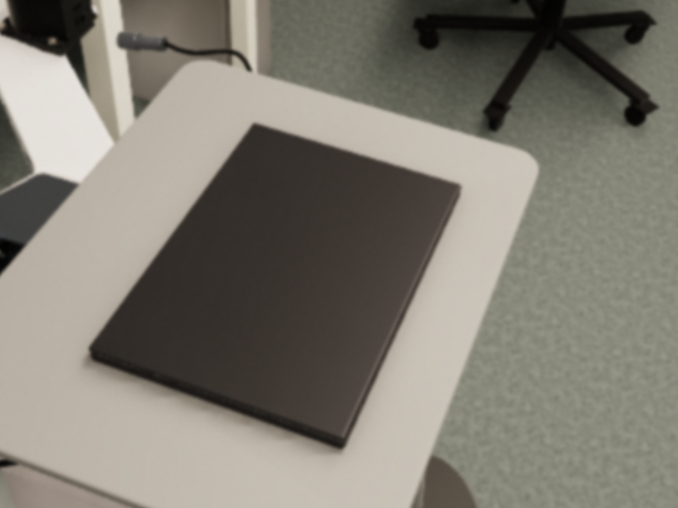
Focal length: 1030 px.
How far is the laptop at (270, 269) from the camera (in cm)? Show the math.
True span ≈ 23.2 cm
Edges: (176, 227), (399, 328)
Apparent span = sqrt((399 - 176)^2 + (328 - 227)^2) = 245 px
Distance = focal length * true span / apparent span = 1030 * 23.2 / 245 = 97.5 cm
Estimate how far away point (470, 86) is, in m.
2.52
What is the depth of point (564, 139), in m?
2.40
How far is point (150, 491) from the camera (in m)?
0.79
